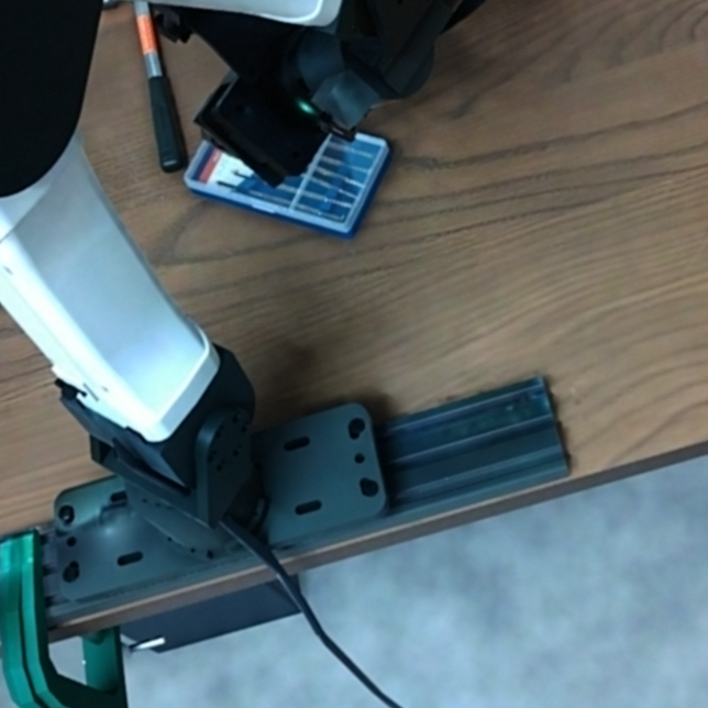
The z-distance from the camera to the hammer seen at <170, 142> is 91.9 centimetres.
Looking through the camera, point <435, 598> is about 151.2 centimetres away.
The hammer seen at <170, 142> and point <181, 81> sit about 6.3 centimetres from each other.
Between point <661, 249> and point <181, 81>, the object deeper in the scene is point <181, 81>.
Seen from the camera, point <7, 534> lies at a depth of 83.9 centimetres.
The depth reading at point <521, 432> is 76.9 centimetres.
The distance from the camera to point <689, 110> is 84.2 centimetres.
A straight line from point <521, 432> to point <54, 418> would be 31.3 centimetres long.
